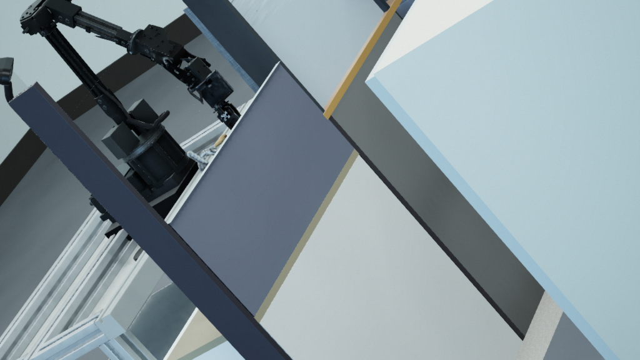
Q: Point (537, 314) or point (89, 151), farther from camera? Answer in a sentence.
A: Comparing point (537, 314) with point (89, 151), the object at greater depth is point (537, 314).
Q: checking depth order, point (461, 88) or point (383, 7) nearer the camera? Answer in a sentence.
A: In the depth comparison of point (461, 88) and point (383, 7), the closer one is point (461, 88).
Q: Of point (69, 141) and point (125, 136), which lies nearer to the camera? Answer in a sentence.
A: Comparing point (69, 141) with point (125, 136), the nearer to the camera is point (69, 141).
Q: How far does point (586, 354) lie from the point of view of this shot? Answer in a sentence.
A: In camera coordinates, point (586, 354) has a depth of 337 cm.
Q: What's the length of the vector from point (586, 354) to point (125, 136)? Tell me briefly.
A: Straight-line distance, point (586, 354) to point (125, 136): 93 cm.
